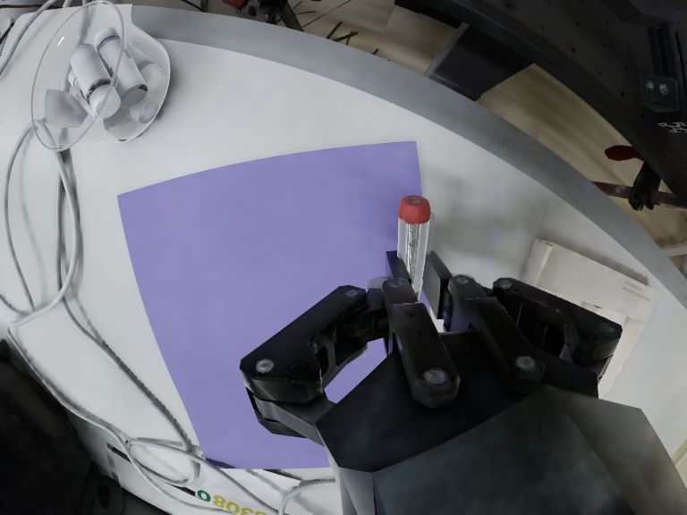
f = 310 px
What is the distance between the camera and the power strip cord located at (256, 500)?

Around 26.9 centimetres.

Is it the case that the surface at (604, 138) is closer to the camera than the clear container located at (63, 127)?

No.

Which is farther from the spot the photo was taken from, the surface at (237, 420) or the screwdriver located at (422, 231)?

The surface at (237, 420).

The surface at (152, 143) — depth?

Around 21.1 centimetres.

How far is the power strip cord located at (256, 500) away from the screwdriver located at (422, 231)?

Around 35.1 centimetres.

